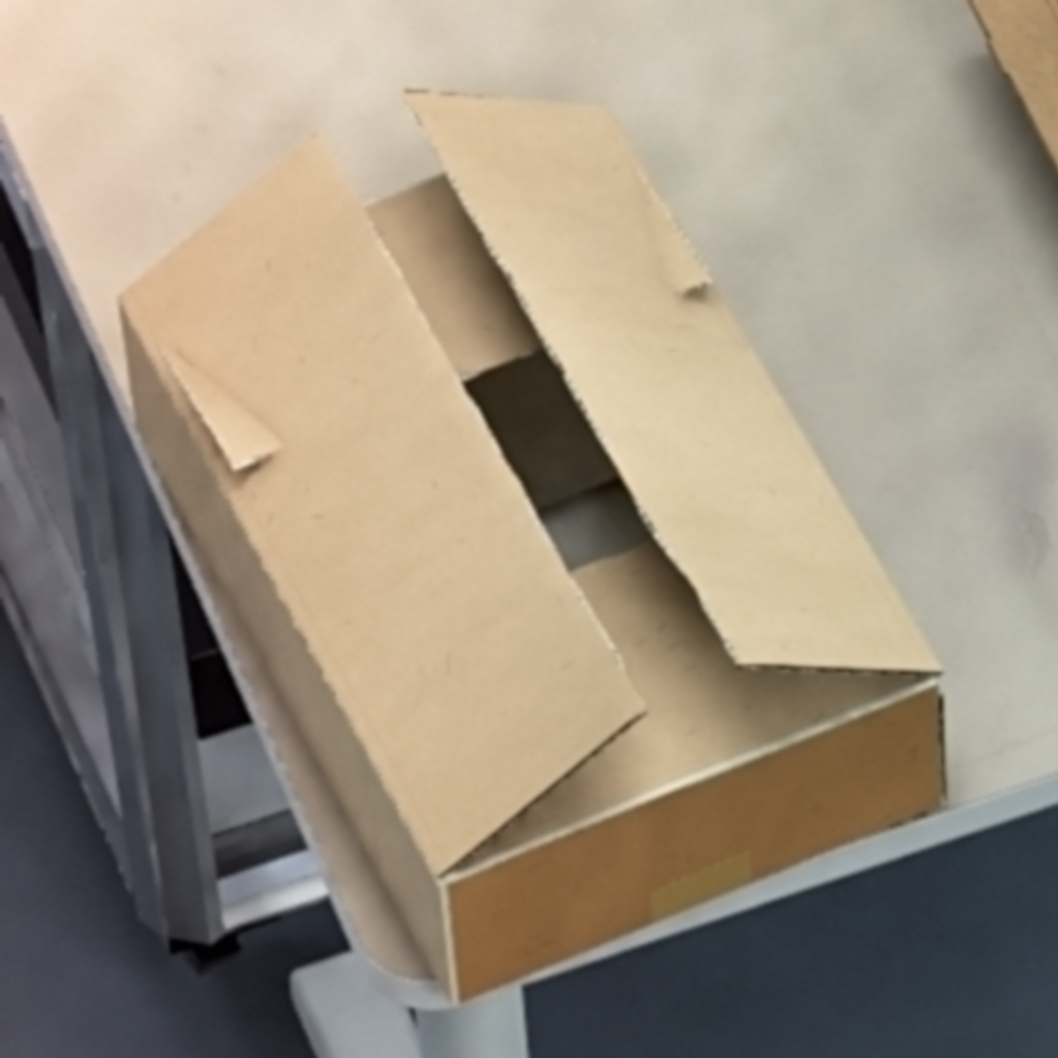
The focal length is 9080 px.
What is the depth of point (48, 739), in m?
5.134
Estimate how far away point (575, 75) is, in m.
4.262
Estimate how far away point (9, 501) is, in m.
5.061
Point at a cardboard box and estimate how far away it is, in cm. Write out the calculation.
Pixel: (673, 601)
Edges: (314, 135), (727, 893)
Apparent size = √((727 - 314)² + (893 - 135)²) = 863 px
Actual size ≈ 38.6 cm
Depth = focal length × actual size / apparent size = 9080 × 38.6 / 863 = 406.1 cm
